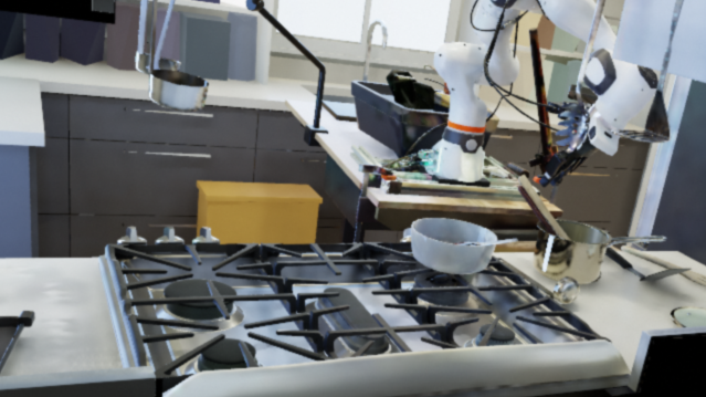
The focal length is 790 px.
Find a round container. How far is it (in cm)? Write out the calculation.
Pixel: (435, 238)
Endpoints: (411, 239), (492, 253)
Apparent size = sqrt((492 - 411)^2 + (253 - 239)^2) = 82 px
Real size ≈ 16.4 cm
Distance = focal length * real size / apparent size = 790 * 16.4 / 82 = 158.0 cm
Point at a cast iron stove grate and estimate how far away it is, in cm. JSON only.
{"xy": [302, 324], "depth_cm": 128.9}
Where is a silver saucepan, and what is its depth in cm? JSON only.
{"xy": [547, 256], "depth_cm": 175.4}
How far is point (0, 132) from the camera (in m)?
2.182
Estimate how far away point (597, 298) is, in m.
1.711
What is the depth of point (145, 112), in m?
3.110
